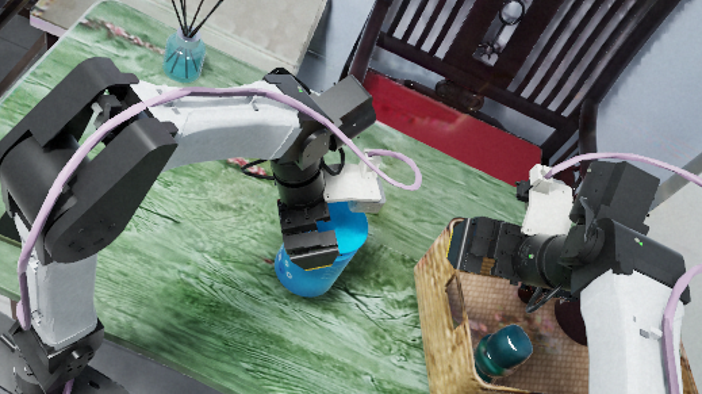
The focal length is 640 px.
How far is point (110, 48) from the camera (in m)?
1.12
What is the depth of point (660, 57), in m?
1.65
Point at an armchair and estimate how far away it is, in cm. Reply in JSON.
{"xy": [483, 80], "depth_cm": 168.8}
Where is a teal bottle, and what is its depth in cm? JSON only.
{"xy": [175, 62], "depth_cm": 108.4}
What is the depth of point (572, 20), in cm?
163.6
